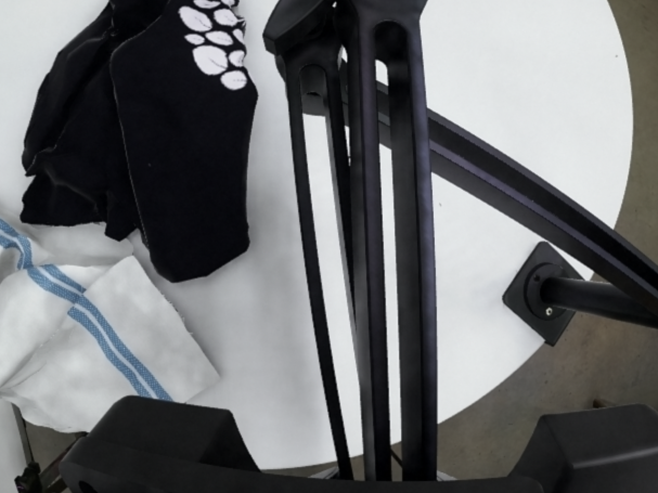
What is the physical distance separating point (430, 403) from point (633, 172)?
1.505 m

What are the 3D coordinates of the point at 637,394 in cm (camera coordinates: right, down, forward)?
(115.3, 56.2, 110.2)

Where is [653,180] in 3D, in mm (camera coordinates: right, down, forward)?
(1200, -266, 1122)

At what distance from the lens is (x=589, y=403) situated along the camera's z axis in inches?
42.75

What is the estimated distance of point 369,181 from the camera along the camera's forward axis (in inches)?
3.70

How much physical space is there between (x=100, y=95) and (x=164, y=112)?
0.058 metres

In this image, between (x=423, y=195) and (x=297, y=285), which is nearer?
(x=423, y=195)

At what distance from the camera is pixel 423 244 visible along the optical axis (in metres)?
0.095

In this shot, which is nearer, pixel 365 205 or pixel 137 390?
pixel 365 205

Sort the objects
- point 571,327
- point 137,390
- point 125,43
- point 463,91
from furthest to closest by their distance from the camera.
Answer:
point 571,327, point 463,91, point 137,390, point 125,43

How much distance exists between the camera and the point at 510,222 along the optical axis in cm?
34.8

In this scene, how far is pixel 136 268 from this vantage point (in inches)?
11.49

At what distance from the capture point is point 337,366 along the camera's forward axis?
1.106 feet

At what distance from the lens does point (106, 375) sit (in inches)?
12.11

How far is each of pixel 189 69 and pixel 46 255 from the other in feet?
0.649

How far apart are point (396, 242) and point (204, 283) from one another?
252 millimetres

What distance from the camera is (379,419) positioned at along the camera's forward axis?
0.307 ft
